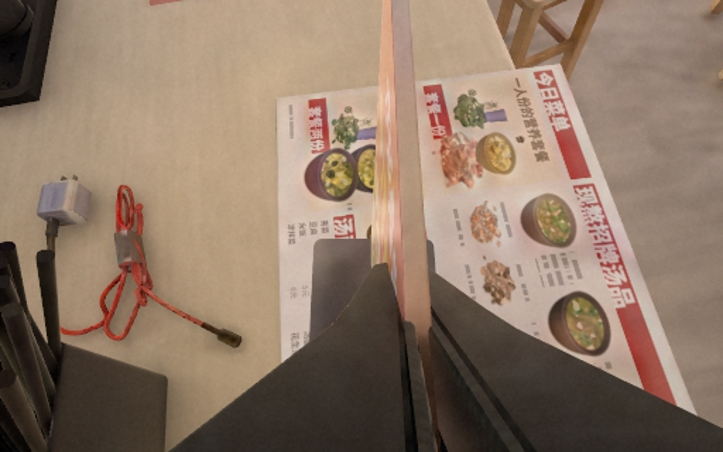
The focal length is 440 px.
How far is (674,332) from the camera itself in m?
1.047

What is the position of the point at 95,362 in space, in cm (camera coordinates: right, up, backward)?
(-15.5, -7.9, -25.5)

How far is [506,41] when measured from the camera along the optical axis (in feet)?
4.789

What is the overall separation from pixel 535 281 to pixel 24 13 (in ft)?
1.948

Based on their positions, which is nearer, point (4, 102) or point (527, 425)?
point (527, 425)

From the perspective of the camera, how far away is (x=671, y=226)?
115.7 cm

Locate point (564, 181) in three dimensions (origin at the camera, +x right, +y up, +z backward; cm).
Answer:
(18.3, 4.0, -39.6)

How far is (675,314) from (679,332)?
4.4 cm

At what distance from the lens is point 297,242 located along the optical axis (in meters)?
0.387

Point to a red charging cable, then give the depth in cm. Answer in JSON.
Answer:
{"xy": [132, 260], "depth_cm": 36.5}

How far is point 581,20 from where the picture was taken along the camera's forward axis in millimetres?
1091

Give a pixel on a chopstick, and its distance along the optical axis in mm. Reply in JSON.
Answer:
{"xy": [10, 400], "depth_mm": 154}

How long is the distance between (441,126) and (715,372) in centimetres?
102.9

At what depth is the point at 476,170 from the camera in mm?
406

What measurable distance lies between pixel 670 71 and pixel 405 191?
5.560 feet

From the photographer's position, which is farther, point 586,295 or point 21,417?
point 586,295

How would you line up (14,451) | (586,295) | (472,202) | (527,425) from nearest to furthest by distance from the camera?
(527,425)
(14,451)
(586,295)
(472,202)

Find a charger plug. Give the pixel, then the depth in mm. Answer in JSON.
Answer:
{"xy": [71, 211], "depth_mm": 386}

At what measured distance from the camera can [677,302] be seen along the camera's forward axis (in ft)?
3.527

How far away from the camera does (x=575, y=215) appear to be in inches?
15.02
